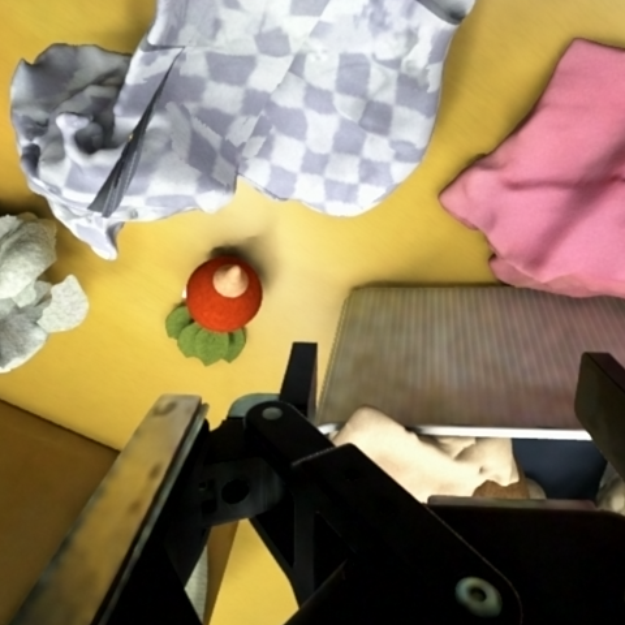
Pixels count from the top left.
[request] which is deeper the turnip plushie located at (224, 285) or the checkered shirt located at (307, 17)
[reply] the turnip plushie
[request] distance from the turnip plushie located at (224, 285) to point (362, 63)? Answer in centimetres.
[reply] roughly 20.7 centimeters
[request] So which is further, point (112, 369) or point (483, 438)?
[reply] point (112, 369)
